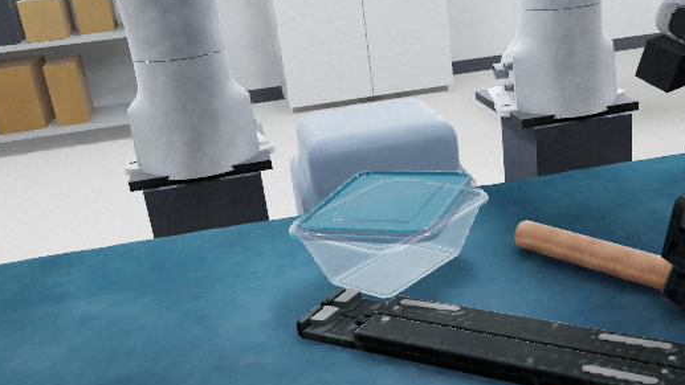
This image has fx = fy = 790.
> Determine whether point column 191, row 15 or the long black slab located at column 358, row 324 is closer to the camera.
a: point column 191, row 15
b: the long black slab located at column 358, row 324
b
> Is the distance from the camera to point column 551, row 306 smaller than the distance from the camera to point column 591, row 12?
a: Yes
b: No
a
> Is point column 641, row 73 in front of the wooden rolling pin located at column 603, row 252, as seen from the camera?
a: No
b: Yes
b
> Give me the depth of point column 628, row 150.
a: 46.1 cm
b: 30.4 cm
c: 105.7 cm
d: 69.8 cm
c
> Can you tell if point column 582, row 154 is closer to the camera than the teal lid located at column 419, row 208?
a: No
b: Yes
a
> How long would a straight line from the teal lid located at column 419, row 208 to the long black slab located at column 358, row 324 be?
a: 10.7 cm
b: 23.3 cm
a
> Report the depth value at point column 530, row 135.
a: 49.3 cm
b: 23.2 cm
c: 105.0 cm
c
